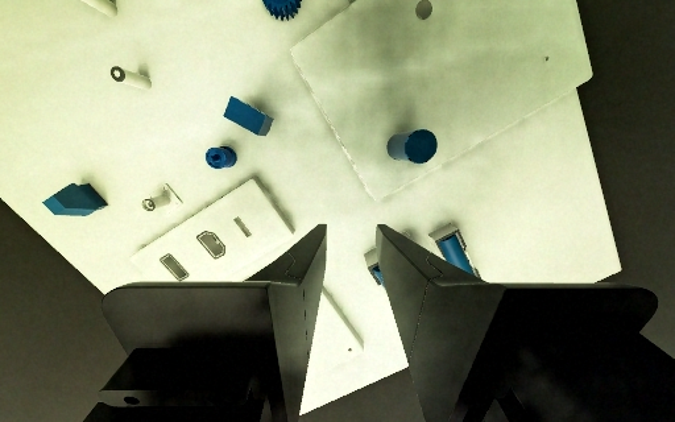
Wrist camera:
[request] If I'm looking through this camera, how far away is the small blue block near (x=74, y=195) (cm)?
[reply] 14.6cm
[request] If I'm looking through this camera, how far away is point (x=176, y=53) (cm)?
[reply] 13.8cm
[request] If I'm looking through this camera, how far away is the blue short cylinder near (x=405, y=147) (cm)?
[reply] 10.8cm
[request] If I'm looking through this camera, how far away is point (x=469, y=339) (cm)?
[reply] 4.6cm
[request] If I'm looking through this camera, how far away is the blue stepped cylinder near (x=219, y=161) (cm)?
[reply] 14.4cm
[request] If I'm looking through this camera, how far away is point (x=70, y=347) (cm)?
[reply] 20.9cm
